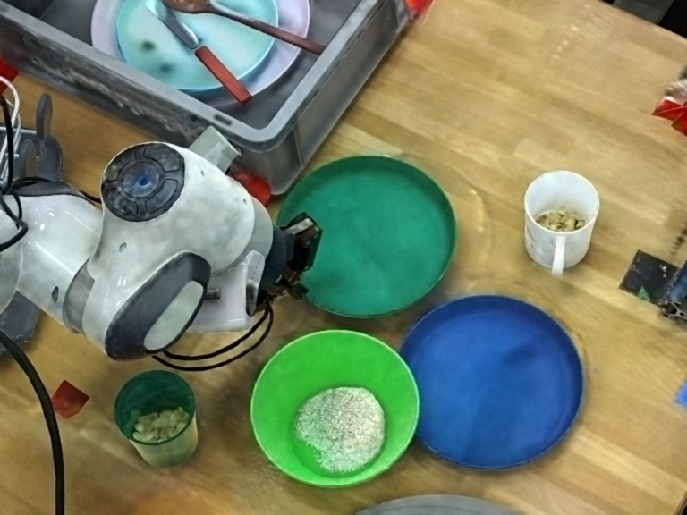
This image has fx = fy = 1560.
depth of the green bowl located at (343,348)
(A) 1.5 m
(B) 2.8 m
A
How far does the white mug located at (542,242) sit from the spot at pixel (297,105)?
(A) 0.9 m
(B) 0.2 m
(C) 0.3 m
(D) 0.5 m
C
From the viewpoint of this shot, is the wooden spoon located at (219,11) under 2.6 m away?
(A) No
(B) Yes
B
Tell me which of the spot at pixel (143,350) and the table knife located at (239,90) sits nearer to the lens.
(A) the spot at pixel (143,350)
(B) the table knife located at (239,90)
A
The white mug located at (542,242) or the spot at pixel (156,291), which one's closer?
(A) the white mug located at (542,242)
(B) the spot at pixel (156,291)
B
